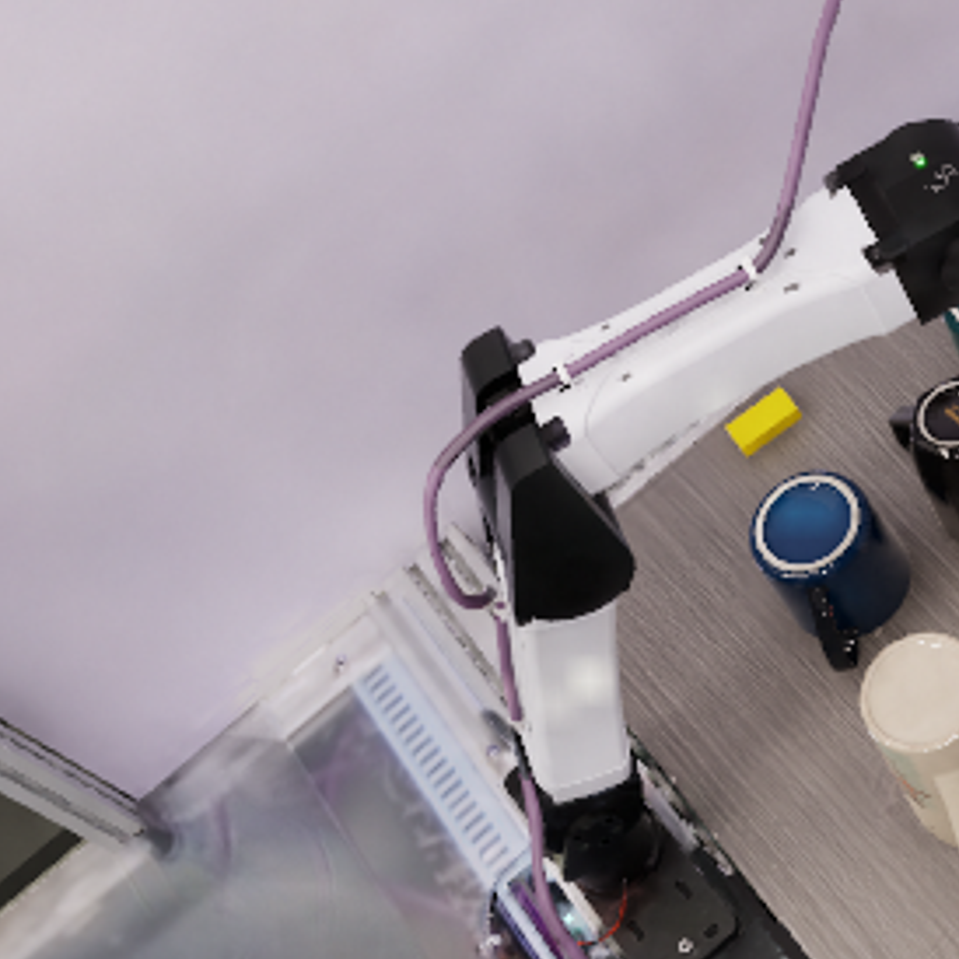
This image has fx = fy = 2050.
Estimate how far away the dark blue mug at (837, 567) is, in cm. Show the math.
Actual size: about 11.6 cm
Opposite edges: (777, 486), (881, 626)
Size in the image = sqrt((881 - 777)^2 + (626 - 486)^2) = 174 px
Distance = focal length * actual size / size in the image = 2050 * 11.6 / 174 = 136.7 cm
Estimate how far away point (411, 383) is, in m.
1.414
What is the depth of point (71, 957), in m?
1.448
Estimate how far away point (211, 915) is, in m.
1.425
